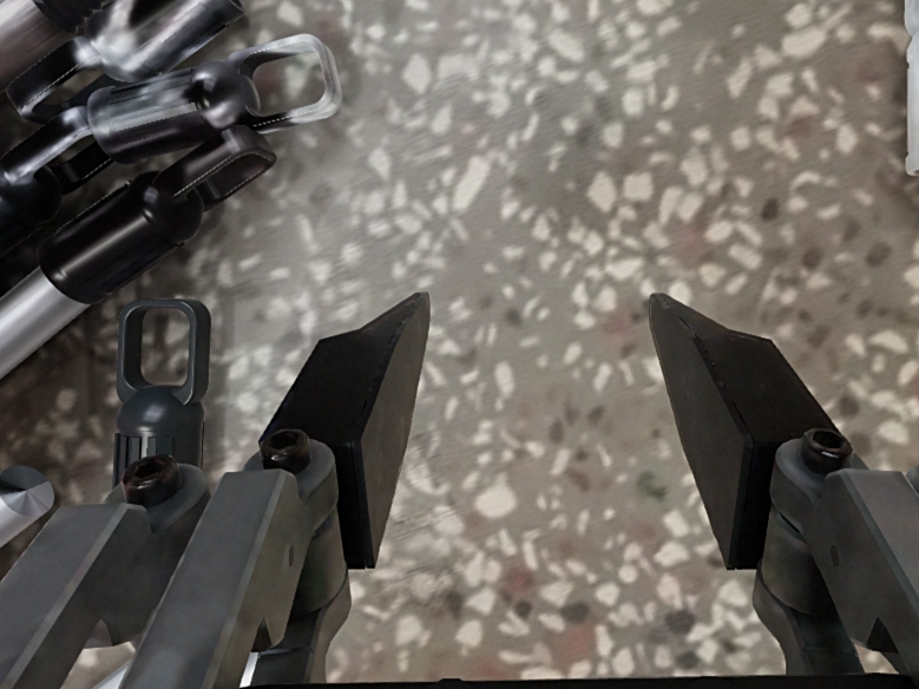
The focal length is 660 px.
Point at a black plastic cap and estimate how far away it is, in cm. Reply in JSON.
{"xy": [106, 231], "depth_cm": 21.9}
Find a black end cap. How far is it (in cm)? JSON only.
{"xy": [152, 420], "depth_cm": 21.7}
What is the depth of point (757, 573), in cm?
8.0
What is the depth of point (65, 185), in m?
0.241
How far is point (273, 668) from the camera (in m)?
0.069
